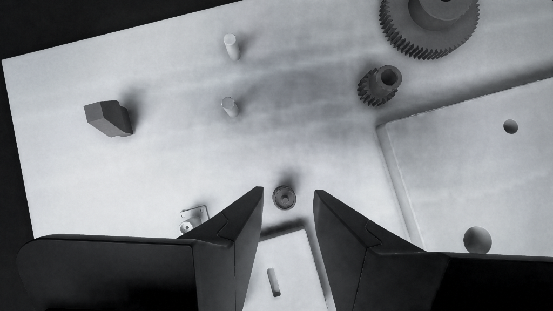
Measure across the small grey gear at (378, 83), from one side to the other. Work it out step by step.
Real size ~ 2.2 cm
Opposite edges: (367, 72), (392, 97)
Apparent size = sqrt((392 - 367)**2 + (97 - 72)**2) = 35 px
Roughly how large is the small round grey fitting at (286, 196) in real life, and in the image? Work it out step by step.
Real size ~ 1.3 cm
Opposite edges: (273, 203), (294, 193)
Apparent size = sqrt((294 - 273)**2 + (203 - 193)**2) = 23 px
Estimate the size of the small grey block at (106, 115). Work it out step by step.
Real size ~ 2.2 cm
Opposite edges: (103, 101), (112, 137)
Apparent size = sqrt((112 - 103)**2 + (137 - 101)**2) = 37 px
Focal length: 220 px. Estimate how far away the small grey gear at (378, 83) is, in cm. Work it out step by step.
Depth = focal length * real size / apparent size = 220 * 2.2 / 35 = 13.8 cm
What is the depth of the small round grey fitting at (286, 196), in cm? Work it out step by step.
Depth = focal length * real size / apparent size = 220 * 1.3 / 23 = 12.4 cm
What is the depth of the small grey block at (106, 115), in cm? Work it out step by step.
Depth = focal length * real size / apparent size = 220 * 2.2 / 37 = 13.1 cm
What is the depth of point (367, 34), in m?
0.153
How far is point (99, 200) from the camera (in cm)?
14.1
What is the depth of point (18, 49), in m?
0.155
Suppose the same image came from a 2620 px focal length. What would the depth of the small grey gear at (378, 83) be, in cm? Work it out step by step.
Depth = focal length * real size / apparent size = 2620 * 2.2 / 35 = 164.7 cm
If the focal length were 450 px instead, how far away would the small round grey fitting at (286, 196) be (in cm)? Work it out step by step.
Depth = focal length * real size / apparent size = 450 * 1.3 / 23 = 25.4 cm
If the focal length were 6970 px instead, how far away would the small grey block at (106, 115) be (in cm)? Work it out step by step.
Depth = focal length * real size / apparent size = 6970 * 2.2 / 37 = 414.4 cm
